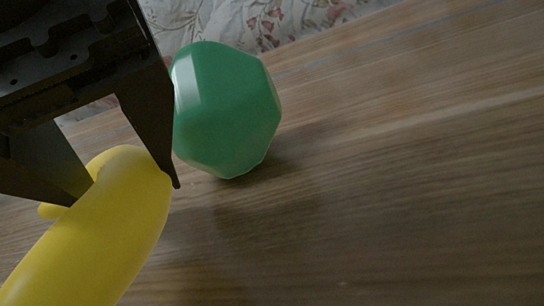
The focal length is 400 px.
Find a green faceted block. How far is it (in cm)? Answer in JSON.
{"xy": [232, 110], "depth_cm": 24.3}
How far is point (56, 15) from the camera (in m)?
0.132
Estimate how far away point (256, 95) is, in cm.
25.4
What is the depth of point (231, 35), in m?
0.786
